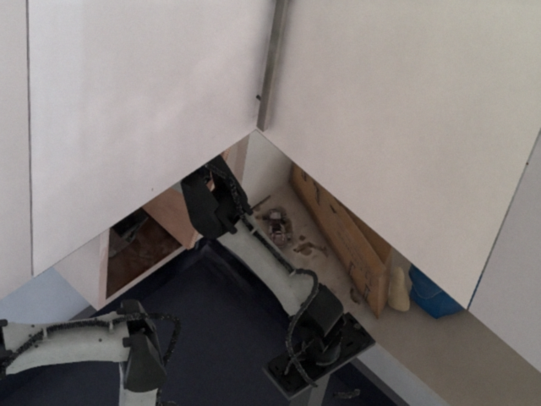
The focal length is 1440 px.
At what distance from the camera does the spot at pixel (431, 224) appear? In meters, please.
2.08 m
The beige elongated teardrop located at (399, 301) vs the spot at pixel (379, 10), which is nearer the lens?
the spot at pixel (379, 10)
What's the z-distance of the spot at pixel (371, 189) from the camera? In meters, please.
2.15 m
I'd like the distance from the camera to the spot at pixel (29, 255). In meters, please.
2.02 m
